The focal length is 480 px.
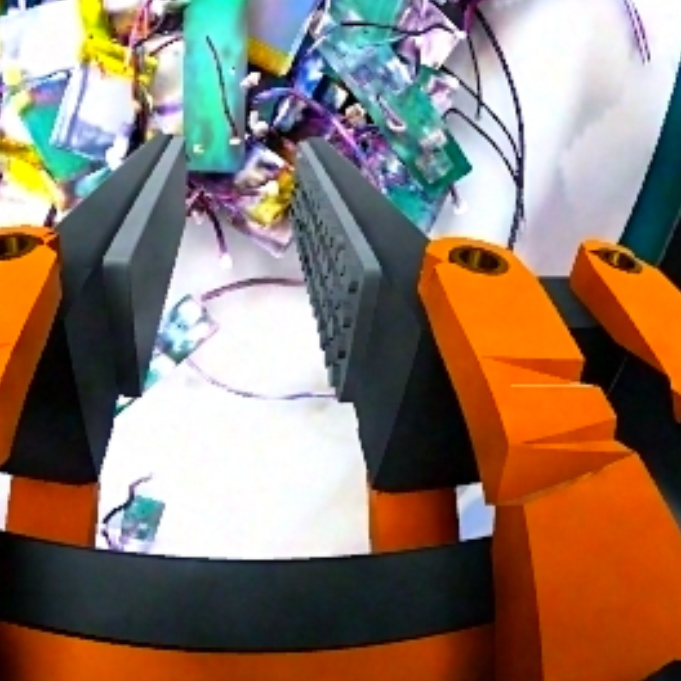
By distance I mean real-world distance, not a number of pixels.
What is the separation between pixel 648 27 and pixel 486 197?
4.49 inches

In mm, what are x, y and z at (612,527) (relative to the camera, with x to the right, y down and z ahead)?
(14, 10, 21)

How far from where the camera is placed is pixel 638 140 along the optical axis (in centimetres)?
17.2

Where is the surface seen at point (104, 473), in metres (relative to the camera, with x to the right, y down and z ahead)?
(-0.100, 0.064, 0.193)

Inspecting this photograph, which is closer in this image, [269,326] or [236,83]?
[236,83]

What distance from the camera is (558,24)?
0.143m

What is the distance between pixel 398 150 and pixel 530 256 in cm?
7.8

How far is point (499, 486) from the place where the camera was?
25 mm

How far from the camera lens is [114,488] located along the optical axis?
0.198m

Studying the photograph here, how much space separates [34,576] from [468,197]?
0.560 feet

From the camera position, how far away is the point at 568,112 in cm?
16.0

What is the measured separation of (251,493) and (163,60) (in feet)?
0.585

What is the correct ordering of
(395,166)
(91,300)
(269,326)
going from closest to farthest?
(91,300), (395,166), (269,326)

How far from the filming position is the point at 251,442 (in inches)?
7.73

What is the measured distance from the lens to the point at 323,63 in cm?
12.3

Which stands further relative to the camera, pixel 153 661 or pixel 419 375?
pixel 419 375

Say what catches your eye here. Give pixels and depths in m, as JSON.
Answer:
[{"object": "green circuit board", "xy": [215, 16], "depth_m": 0.102}]

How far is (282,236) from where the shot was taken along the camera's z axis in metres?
0.146
